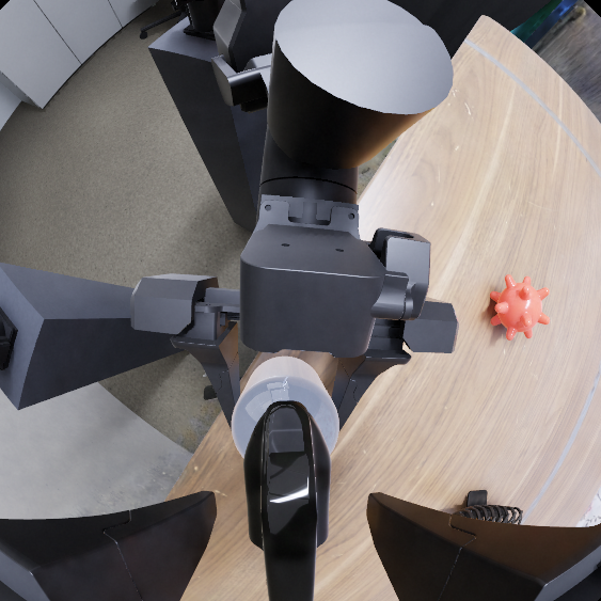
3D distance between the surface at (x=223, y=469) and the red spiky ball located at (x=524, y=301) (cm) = 32.6
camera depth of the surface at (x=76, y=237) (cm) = 107.2
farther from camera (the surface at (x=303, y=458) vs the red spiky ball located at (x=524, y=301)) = red spiky ball located at (x=524, y=301)
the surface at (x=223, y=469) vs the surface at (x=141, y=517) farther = surface at (x=223, y=469)
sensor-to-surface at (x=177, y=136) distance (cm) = 112.7
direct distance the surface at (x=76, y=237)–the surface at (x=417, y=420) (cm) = 150.1
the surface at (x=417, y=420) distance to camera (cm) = 25.2
